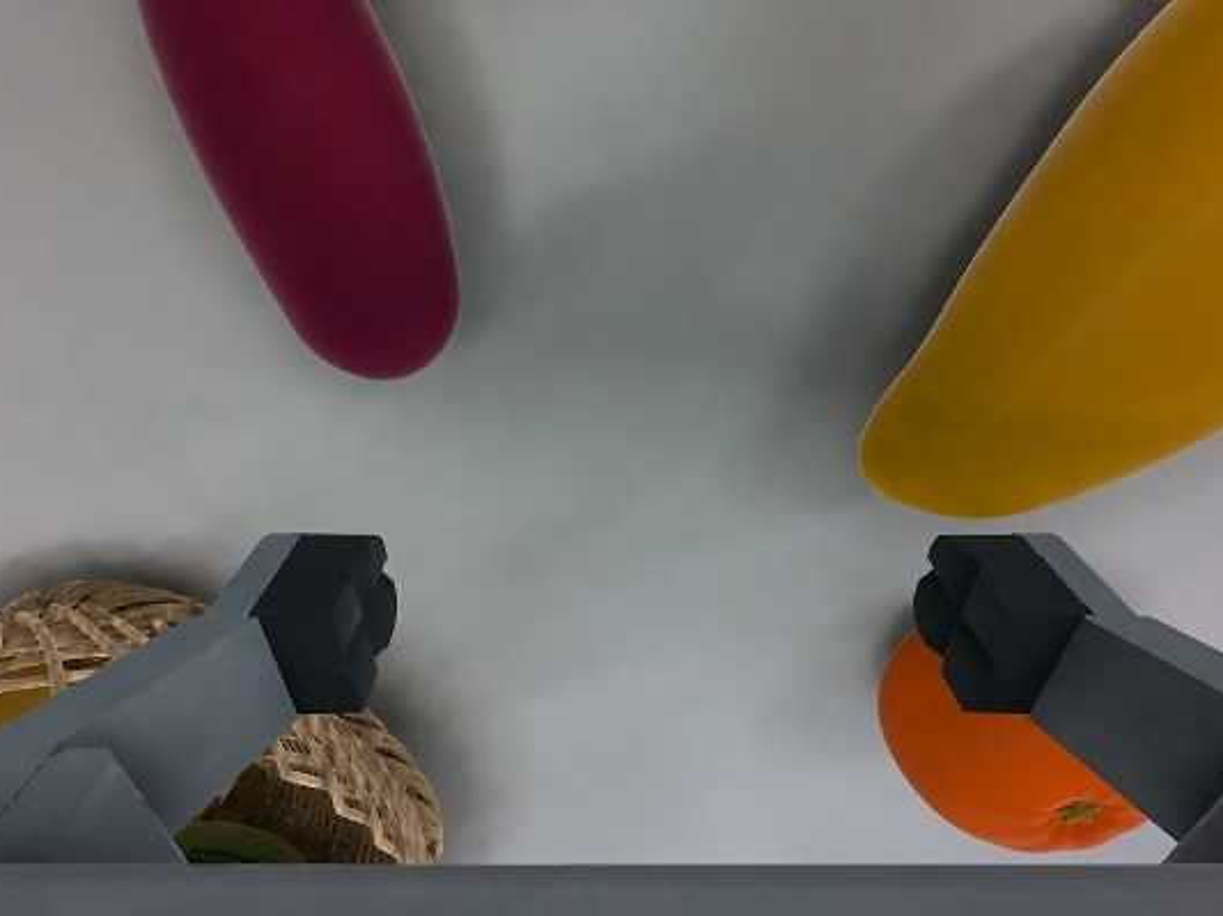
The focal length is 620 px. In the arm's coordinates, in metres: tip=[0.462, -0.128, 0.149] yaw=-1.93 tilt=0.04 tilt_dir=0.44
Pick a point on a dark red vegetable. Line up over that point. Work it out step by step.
Dark red vegetable: pixel (379, 301)
Where the gripper would land: (644, 354)
Offset right in the image ≈ -0.056 m
Offset up in the image ≈ 0.023 m
Image right, in the arm's axes = (cos(yaw), sin(yaw)) = (cos(-1.93), sin(-1.93)) = (-0.352, -0.936)
Image up, in the arm's axes = (-sin(yaw), cos(yaw)) = (0.936, -0.352)
Move = offset right × image right + offset up × image up = -0.056 × (-0.352, -0.936) + 0.023 × (0.936, -0.352) = (0.041, 0.044) m
Goal = tip + move = (0.462, -0.128) + (0.041, 0.044) = (0.503, -0.084) m
Distance to move = √(0.041² + 0.044²) = 0.060 m
Lined up to begin with (within 0.02 m)? 0.060 ≥ 0.02, so no
